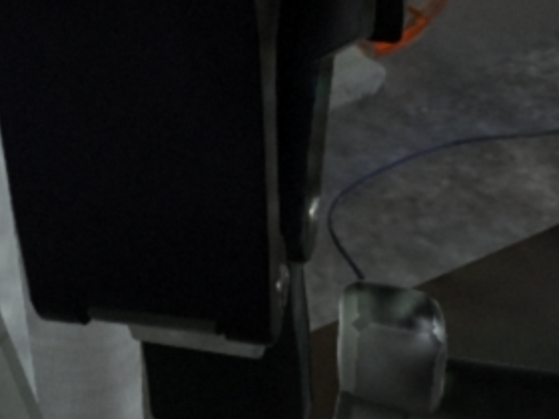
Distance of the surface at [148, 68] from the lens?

~0.167 m

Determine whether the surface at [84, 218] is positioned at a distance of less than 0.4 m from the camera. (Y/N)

Y

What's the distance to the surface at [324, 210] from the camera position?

~2.139 m

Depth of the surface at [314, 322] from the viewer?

~1.957 m

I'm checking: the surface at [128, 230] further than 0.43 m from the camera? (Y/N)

N

